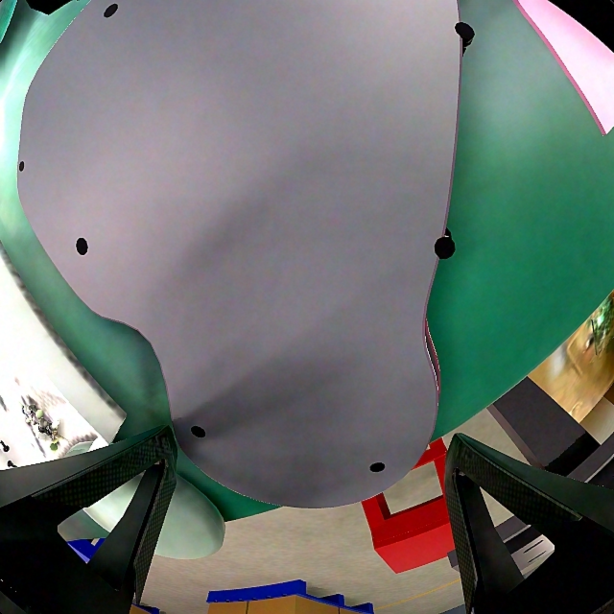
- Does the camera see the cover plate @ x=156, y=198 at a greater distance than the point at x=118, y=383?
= No
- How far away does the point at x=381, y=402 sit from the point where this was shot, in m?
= 0.078
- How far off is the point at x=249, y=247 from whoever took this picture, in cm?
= 6.5
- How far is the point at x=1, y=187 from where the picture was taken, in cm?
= 6.8
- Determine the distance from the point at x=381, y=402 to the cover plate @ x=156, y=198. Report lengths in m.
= 0.078
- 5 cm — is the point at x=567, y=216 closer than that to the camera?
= No
